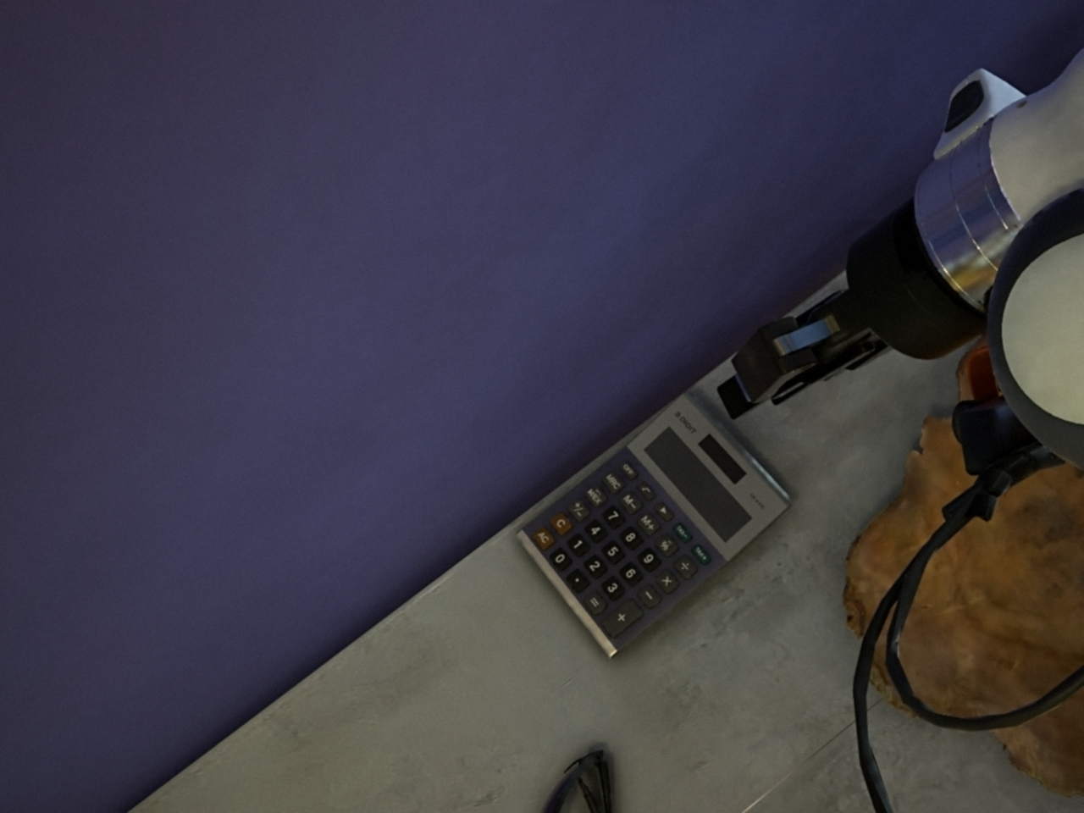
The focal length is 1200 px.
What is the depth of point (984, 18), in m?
0.728
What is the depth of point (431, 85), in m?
0.474
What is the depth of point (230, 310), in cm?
49.3
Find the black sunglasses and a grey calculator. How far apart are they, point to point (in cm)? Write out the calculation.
Black sunglasses: at (585, 761), depth ≈ 67.2 cm
Grey calculator: at (714, 511), depth ≈ 72.3 cm
Difference across the image ≈ 15.7 cm
Depth difference = 72.3 - 67.2 = 5.1 cm
Straight-line distance = √(difference across the image² + depth difference²) = √(15.7² + 5.1²) = 16.5 cm
